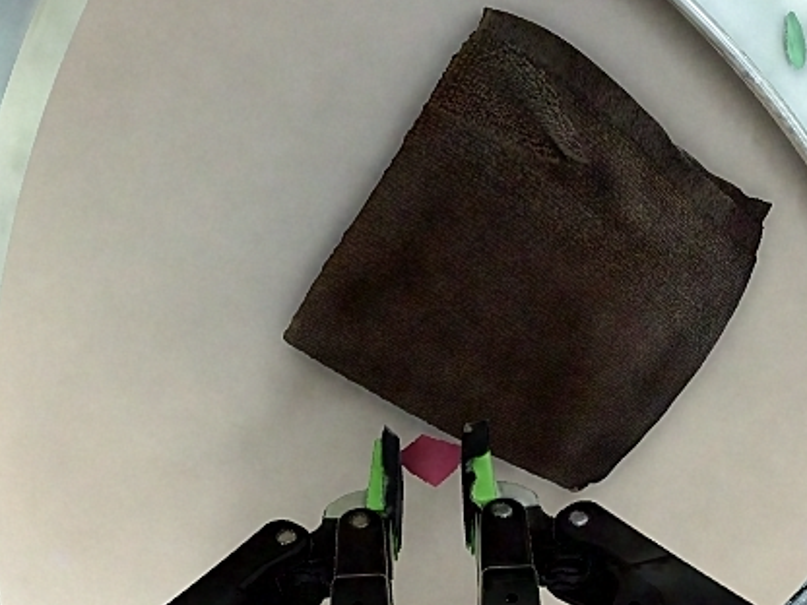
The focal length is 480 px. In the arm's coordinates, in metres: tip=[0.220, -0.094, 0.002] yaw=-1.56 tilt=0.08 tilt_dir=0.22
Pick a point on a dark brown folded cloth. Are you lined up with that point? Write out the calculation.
Dark brown folded cloth: pixel (577, 208)
Spot straight below the gripper: (427, 406)
Gap right in the image ≈ 0.063 m
Gap up in the image ≈ 0.076 m
Image right, in the arm's axes = (cos(yaw), sin(yaw)) = (cos(-1.56), sin(-1.56)) = (0.011, -1.000)
Image up, in the arm's axes = (-sin(yaw), cos(yaw)) = (1.000, 0.011)
Move = gap right × image right + gap up × image up = 0.063 × (0.011, -1.000) + 0.076 × (1.000, 0.011) = (0.077, -0.062) m
New position = tip + move = (0.220, -0.094) + (0.077, -0.062) = (0.297, -0.156) m
Length of the move = √(0.077² + (-0.062)²) = 0.099 m
Lined up (within 0.02 m)? 0.099 ≥ 0.02, so no
